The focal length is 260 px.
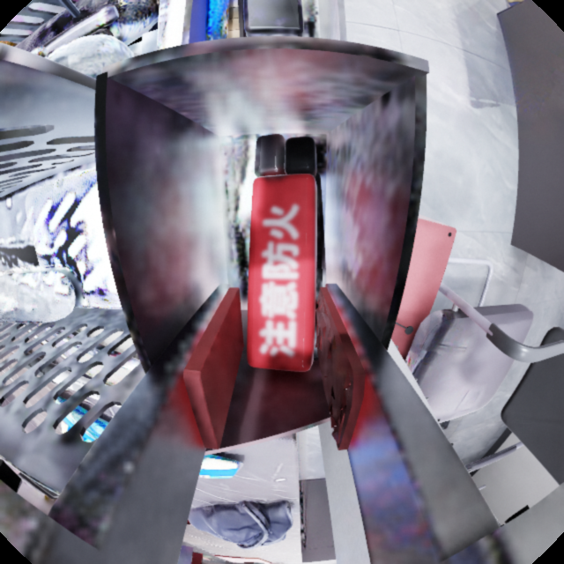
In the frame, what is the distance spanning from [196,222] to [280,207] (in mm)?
26

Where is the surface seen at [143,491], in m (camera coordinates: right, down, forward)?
(-0.016, 0.024, 0.020)

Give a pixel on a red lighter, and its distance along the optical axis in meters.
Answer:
(276, 285), 0.078 meters

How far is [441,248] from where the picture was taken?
0.585m

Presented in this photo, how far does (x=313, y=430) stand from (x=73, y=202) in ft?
5.149

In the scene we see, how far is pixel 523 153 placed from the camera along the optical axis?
685 mm

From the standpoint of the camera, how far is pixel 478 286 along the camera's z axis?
984mm

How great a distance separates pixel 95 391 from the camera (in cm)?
6.7

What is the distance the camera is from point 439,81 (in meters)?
0.635

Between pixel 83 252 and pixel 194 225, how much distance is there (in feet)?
0.266

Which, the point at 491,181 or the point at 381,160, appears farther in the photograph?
the point at 491,181

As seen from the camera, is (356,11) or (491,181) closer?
(356,11)

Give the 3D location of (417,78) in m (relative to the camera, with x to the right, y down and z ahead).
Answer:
(0.019, -0.029, 0.025)

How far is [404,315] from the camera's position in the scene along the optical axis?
664 mm

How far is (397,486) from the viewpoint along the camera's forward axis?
0.070 feet

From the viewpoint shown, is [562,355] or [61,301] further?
[562,355]

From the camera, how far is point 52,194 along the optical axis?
0.088 m

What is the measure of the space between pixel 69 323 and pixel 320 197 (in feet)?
0.446
